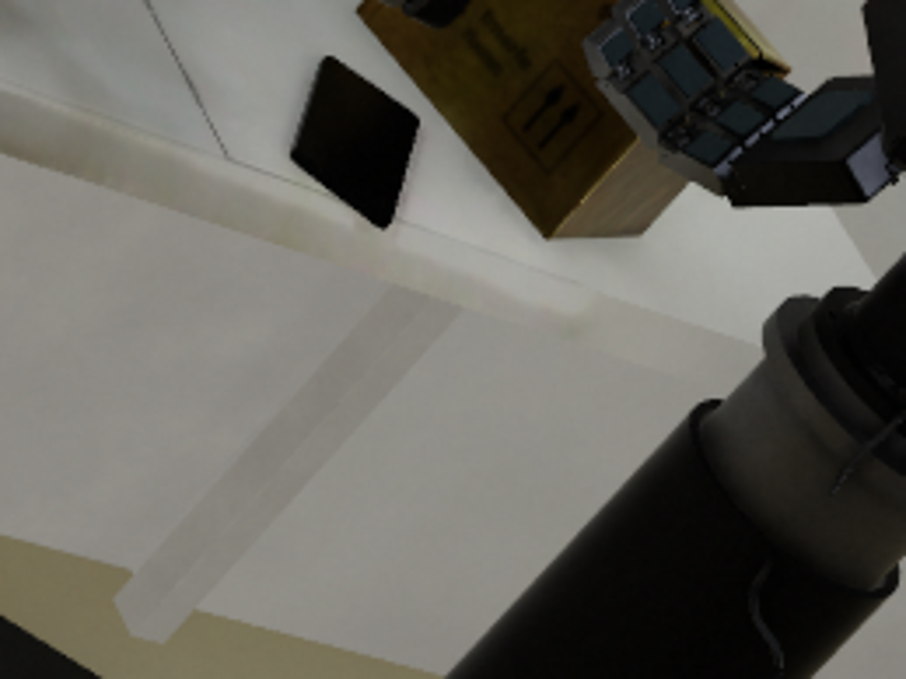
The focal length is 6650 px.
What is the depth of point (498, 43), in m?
4.52
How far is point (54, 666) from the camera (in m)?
4.34
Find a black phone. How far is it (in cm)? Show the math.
Position in the image: (348, 141)
Endpoints: (304, 106), (405, 176)
Size in the image = sqrt((405 - 304)^2 + (176 - 106)^2) = 123 px
Actual size ≈ 8.3 cm
Depth = focal length * actual size / size in the image = 6650 * 8.3 / 123 = 448.7 cm
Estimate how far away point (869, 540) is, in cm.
382.1
